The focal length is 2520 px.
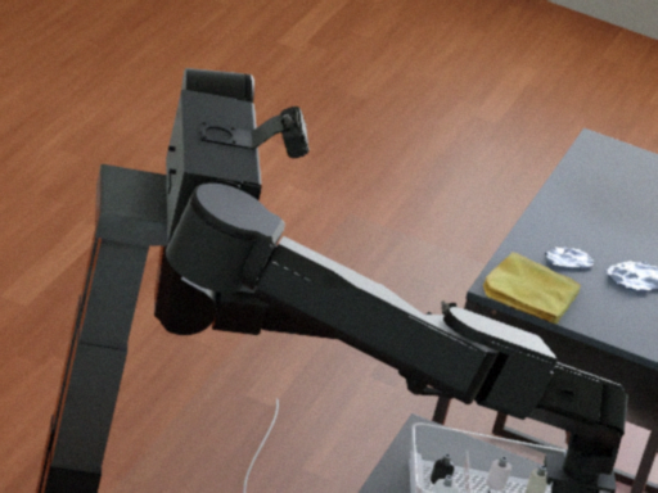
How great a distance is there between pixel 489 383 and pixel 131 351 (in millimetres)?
1915

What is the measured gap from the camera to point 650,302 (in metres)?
4.424

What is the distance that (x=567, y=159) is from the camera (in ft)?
15.903

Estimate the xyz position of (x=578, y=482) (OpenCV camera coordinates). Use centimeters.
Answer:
(36.2, 34.2, 365.2)

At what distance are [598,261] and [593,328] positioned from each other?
0.246m

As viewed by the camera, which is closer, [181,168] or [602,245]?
[181,168]

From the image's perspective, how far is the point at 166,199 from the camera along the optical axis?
144.63 inches

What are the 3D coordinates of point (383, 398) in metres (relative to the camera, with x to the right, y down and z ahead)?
(0.116, 0.323, 5.352)

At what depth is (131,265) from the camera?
11.979 ft

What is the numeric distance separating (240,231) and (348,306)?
0.179 metres

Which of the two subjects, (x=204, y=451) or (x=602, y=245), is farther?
(x=204, y=451)

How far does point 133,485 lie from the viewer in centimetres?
486.7

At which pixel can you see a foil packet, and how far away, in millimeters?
(567, 259), 4472 millimeters

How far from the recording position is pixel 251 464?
4984mm

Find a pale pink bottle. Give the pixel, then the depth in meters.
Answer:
(495, 479), 3.776 meters

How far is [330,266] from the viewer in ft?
11.377

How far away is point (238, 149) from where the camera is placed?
11.832ft

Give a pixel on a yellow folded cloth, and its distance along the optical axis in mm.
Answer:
(544,289), 4351 mm

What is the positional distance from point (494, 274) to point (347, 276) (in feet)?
3.065

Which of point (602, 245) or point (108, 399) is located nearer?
point (108, 399)
